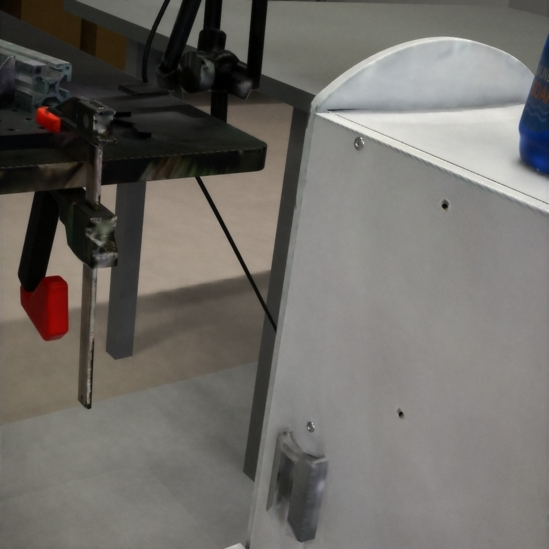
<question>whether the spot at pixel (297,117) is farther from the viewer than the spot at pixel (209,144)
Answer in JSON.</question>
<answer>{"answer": true}</answer>
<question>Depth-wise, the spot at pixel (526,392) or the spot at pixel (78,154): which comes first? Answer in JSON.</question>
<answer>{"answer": "spot at pixel (526,392)"}</answer>
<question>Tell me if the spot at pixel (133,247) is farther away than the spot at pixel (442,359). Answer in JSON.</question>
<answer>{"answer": true}</answer>
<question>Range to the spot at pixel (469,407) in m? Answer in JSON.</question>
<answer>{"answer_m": 0.600}</answer>
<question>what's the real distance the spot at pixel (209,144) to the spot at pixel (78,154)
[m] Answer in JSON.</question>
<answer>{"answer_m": 0.122}</answer>
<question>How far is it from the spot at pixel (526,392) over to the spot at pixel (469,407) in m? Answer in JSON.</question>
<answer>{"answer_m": 0.047}</answer>
